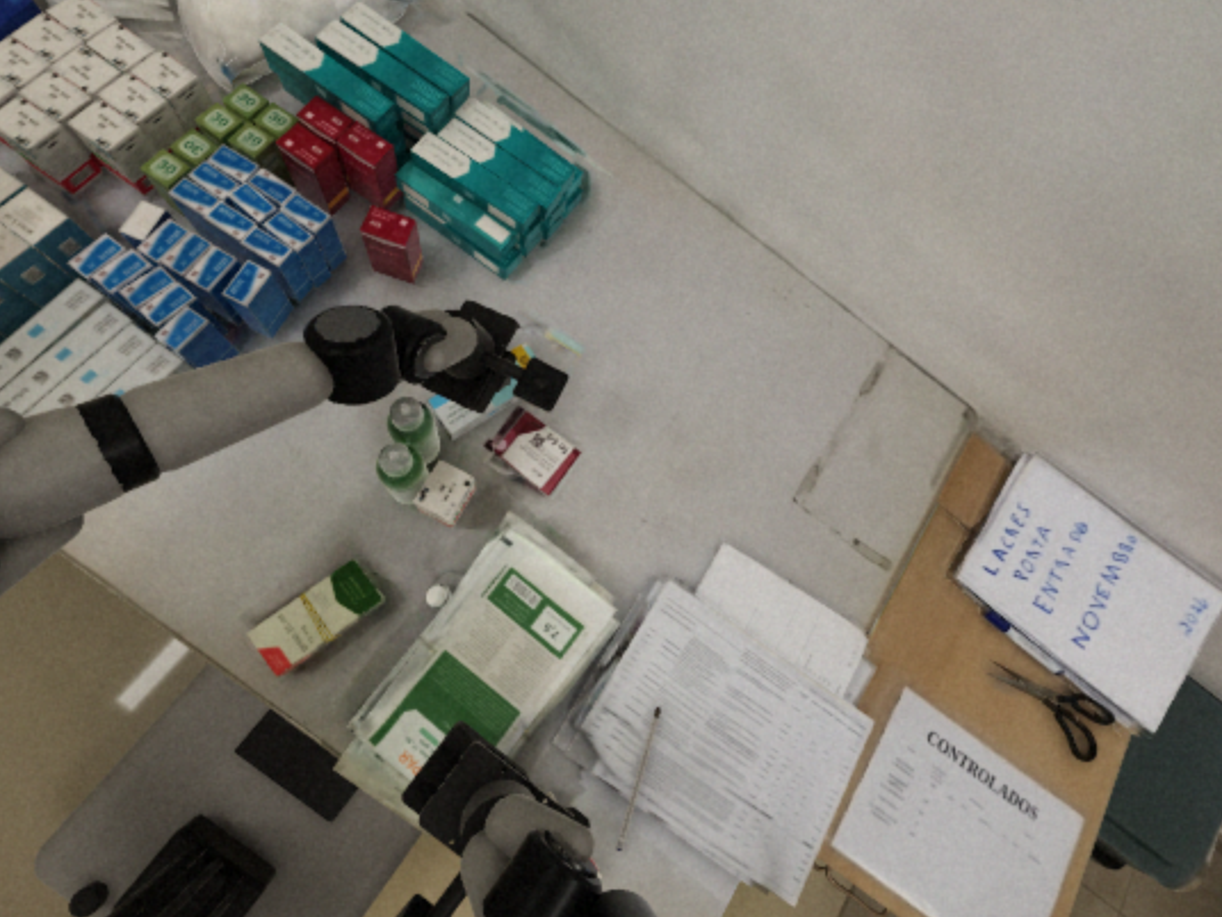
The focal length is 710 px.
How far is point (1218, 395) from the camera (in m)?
0.76
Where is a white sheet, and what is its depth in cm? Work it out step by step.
Pixel: (931, 820)
Opposite edges: (868, 765), (1055, 903)
Apparent size = sqrt((1055 - 868)^2 + (903 - 765)^2) = 232 px
Actual size: about 29.7 cm
Distance = focal length * actual size / apparent size = 710 * 29.7 / 232 = 90.9 cm
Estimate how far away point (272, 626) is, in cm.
68.8
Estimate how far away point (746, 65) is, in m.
0.79
